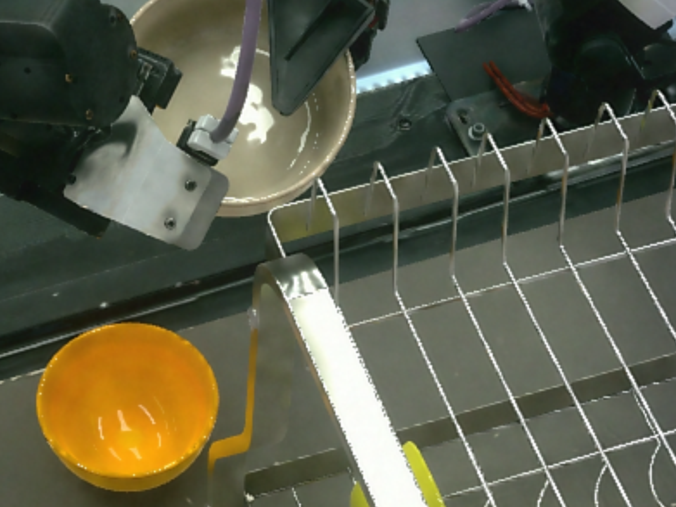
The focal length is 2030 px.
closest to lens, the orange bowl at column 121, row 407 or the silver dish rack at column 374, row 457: silver dish rack
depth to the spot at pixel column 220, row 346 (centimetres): 134
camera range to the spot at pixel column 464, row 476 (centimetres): 130
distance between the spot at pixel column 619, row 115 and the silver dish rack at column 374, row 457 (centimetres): 68
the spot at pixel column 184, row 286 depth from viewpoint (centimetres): 137
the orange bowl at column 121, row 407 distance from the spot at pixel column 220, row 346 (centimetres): 9
